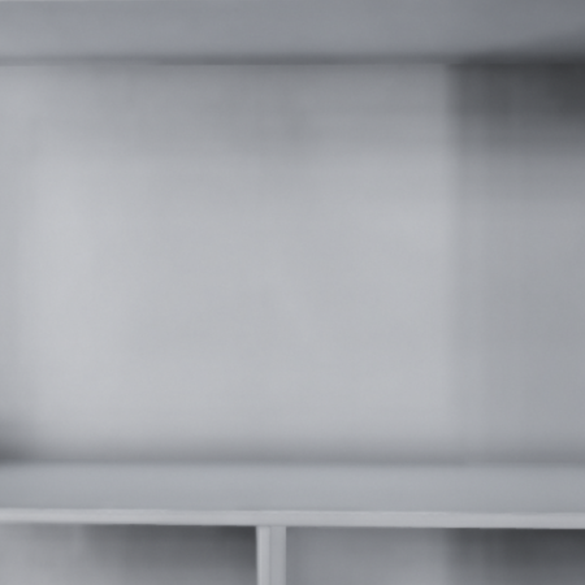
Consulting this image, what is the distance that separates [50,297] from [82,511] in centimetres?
4.7

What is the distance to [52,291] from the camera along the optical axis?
0.167m

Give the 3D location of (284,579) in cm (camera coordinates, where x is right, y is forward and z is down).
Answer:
(-0.1, 16.2, 5.2)

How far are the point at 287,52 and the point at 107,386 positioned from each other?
0.231ft

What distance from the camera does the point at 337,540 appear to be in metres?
0.166

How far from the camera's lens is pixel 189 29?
145 mm

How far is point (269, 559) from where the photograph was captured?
0.135 m

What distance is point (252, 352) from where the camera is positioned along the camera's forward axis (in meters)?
0.166

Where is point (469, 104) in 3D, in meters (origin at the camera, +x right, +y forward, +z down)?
(0.033, 0.161, -0.035)

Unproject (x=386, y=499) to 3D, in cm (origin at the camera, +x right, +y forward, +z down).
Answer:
(1.5, 14.0, 3.3)

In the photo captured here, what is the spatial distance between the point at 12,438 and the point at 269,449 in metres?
0.049

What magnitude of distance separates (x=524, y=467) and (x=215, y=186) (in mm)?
77

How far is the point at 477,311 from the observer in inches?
6.40

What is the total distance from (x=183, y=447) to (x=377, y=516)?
0.155 ft

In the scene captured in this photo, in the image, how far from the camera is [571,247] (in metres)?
0.161

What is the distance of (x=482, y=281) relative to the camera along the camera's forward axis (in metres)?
0.162

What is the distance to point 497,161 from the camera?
0.161 meters

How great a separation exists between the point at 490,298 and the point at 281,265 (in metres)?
0.039
